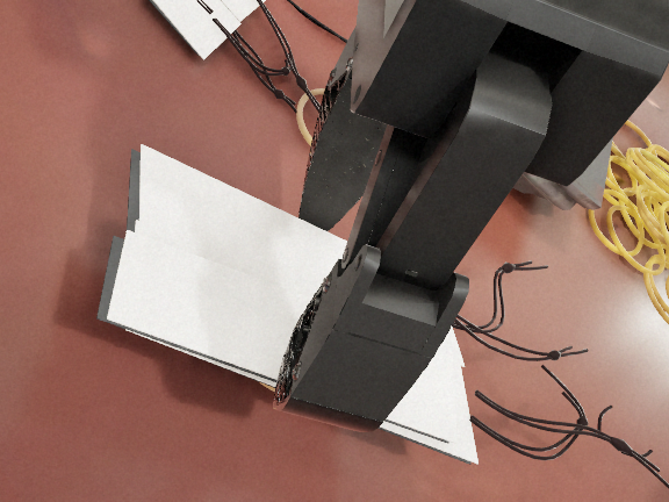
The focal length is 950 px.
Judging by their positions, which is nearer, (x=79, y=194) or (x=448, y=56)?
(x=448, y=56)

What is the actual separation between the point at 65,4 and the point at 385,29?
0.23m

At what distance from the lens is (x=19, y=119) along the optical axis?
13.61 inches

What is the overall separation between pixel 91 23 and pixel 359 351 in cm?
22.9

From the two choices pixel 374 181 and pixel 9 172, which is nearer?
pixel 374 181

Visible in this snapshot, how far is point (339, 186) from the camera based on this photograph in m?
0.33

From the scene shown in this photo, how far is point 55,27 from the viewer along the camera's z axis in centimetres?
38.2

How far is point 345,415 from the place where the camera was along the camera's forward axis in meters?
0.25

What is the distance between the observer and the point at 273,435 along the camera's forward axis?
332mm

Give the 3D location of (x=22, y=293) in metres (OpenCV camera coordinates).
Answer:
(-0.101, 0.014, 0.307)

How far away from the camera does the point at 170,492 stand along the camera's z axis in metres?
0.30

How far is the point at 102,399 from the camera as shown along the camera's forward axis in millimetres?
303

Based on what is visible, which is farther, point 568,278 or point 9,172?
point 568,278

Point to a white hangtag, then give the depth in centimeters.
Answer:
(198,289), 29.5 centimeters

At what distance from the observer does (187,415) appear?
12.48 inches

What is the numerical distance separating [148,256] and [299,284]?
5.7cm

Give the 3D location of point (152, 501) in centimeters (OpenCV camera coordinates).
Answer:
(-5.6, 7.8, 29.3)

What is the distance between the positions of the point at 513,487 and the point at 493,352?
0.209ft
